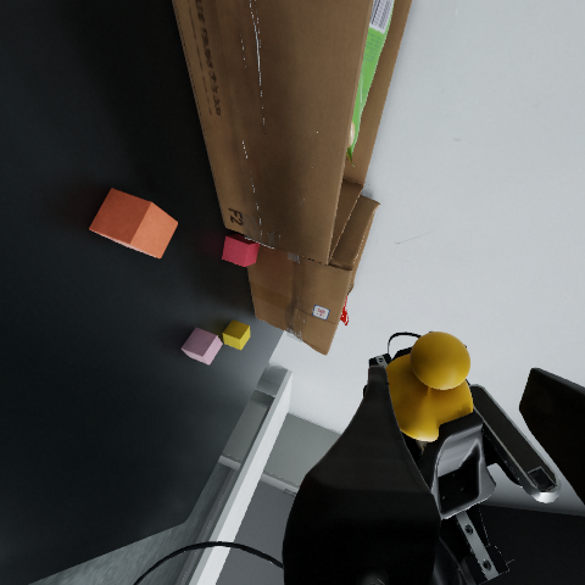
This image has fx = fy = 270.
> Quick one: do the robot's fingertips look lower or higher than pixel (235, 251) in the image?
Lower.
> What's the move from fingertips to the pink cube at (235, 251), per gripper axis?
20.1 centimeters to the left, 1.4 centimeters up and 27.7 centimeters forward.
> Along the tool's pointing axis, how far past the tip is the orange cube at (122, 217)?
About 9.7 centimeters.
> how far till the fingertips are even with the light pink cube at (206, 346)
About 22.8 centimeters.
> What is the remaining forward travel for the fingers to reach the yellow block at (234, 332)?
About 33.6 centimeters.
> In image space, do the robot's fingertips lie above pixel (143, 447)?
Yes.
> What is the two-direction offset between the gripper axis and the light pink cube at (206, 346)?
23.6 centimeters to the left and 11.1 centimeters down.
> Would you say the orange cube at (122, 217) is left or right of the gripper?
Left.
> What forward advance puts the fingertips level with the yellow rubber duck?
About 1.4 centimeters.
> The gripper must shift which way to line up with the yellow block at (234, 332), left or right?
Left.
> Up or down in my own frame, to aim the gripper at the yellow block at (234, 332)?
Down.
